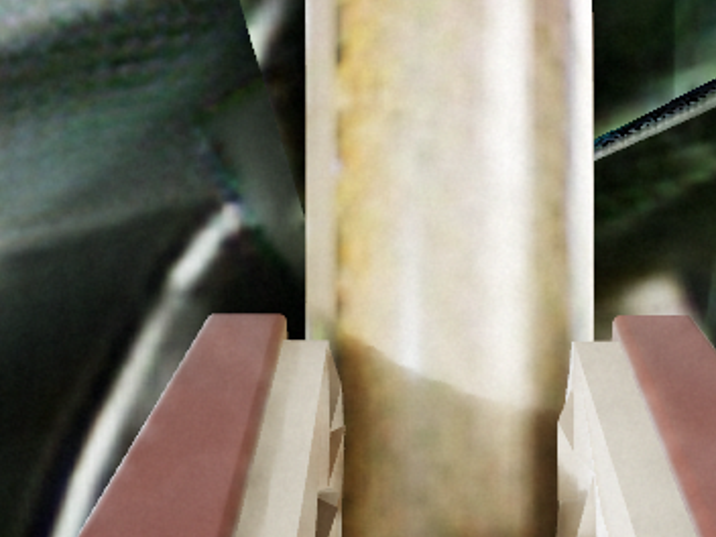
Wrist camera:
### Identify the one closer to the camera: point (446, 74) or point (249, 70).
point (446, 74)

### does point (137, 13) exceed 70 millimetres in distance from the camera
Yes.

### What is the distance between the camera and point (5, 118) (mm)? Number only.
107

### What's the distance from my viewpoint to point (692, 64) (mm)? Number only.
80

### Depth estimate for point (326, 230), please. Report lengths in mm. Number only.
70

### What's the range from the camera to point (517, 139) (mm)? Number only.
67

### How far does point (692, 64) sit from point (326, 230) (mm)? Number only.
23

